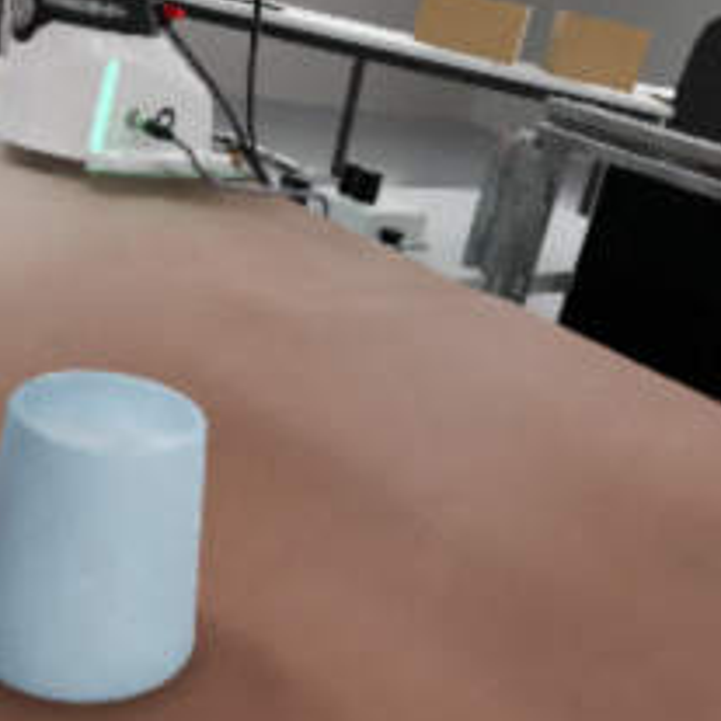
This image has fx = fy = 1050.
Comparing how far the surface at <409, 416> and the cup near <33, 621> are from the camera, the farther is the surface at <409, 416>.
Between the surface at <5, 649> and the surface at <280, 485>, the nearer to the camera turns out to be the surface at <5, 649>.
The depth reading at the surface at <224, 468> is 47 cm.
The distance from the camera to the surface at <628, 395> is 70 cm.
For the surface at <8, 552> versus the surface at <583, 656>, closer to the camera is the surface at <8, 552>.
